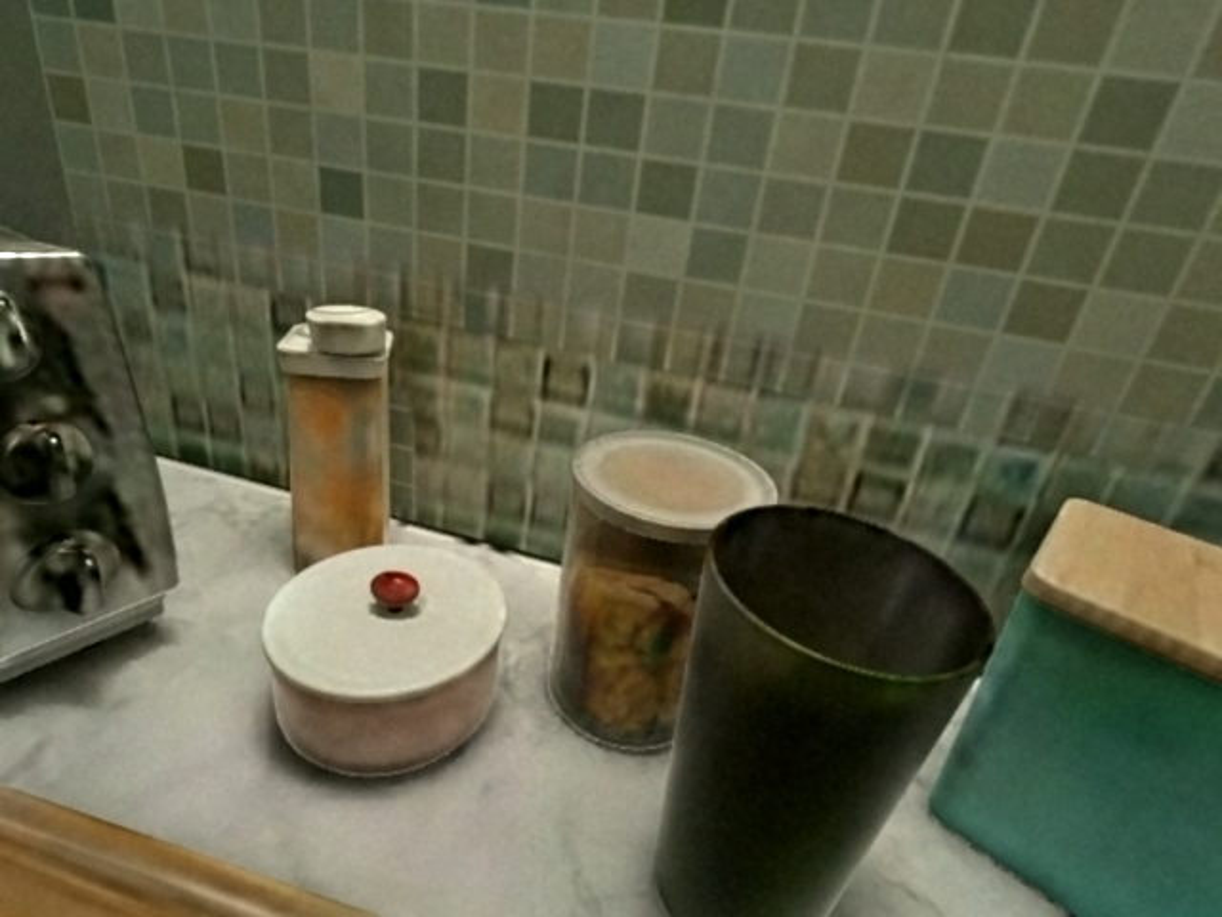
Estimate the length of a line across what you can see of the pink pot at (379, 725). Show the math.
Actual size ~ 9.4 cm
Opposite edges: (281, 725), (490, 706)
Apparent size = sqrt((490 - 281)**2 + (725 - 706)**2) = 210 px
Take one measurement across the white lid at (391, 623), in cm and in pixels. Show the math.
Actual size ~ 11.1 cm
Opposite edges: (262, 623), (505, 623)
Apparent size = 505 - 262 = 243 px
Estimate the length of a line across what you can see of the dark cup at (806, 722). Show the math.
Actual size ~ 8.0 cm
Opposite edges: (679, 700), (935, 745)
Apparent size = sqrt((935 - 679)**2 + (745 - 700)**2) = 260 px
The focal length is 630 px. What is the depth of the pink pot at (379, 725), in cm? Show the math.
Distance from the camera = focal length * actual size / apparent size = 630 * 9.4 / 210 = 28.2 cm
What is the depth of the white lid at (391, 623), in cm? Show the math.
Distance from the camera = focal length * actual size / apparent size = 630 * 11.1 / 243 = 28.8 cm
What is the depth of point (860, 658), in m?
0.254
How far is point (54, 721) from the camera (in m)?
0.297
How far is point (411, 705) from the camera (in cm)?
27.3
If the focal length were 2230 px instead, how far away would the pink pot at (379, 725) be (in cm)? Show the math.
Distance from the camera = focal length * actual size / apparent size = 2230 * 9.4 / 210 = 99.8 cm
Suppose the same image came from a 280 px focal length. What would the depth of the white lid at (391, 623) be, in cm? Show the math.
Distance from the camera = focal length * actual size / apparent size = 280 * 11.1 / 243 = 12.8 cm
